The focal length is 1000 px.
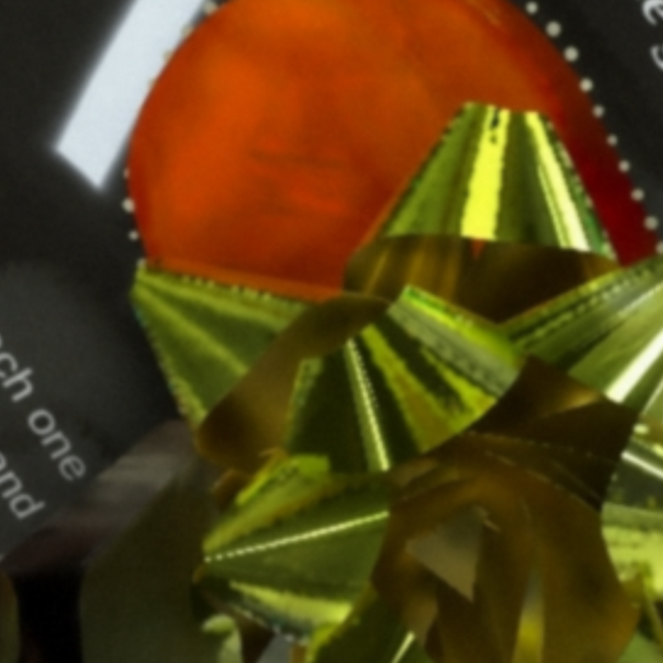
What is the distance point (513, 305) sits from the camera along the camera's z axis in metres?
0.090

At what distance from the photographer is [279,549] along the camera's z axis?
0.072 meters

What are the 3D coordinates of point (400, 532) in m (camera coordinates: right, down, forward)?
(0.006, 0.018, 0.091)

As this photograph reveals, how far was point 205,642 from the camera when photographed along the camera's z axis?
88mm

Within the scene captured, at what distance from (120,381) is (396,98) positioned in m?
0.041

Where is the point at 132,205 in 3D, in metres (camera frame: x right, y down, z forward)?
(-0.020, -0.013, 0.105)

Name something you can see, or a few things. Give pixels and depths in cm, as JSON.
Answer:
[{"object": "gold bow", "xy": [574, 522], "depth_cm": 8.3}]

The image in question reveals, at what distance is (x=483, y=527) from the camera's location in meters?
0.093

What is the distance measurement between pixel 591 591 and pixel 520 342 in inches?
0.99

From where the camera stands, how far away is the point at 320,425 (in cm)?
7.2

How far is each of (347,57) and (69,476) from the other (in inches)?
2.09

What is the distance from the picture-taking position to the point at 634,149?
0.099 m

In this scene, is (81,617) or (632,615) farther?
(632,615)

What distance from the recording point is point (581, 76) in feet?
0.325

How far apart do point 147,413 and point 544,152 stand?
0.168 feet

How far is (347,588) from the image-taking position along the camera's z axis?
7.5cm
